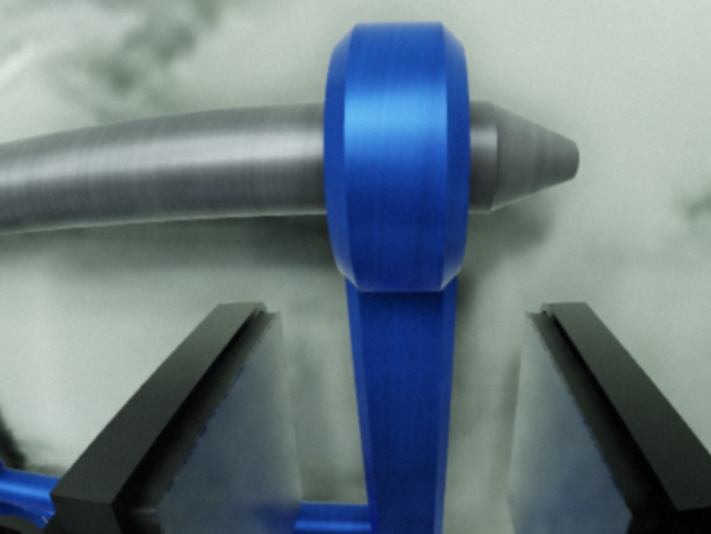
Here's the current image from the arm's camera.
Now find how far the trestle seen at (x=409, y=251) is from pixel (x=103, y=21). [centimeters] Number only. 5.5
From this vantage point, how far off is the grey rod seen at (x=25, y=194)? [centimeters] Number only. 5.5
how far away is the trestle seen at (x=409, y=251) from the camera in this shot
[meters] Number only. 0.045
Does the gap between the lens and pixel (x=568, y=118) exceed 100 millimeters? no
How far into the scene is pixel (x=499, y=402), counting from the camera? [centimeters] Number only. 8.6
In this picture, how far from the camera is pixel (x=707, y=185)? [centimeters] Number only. 6.5
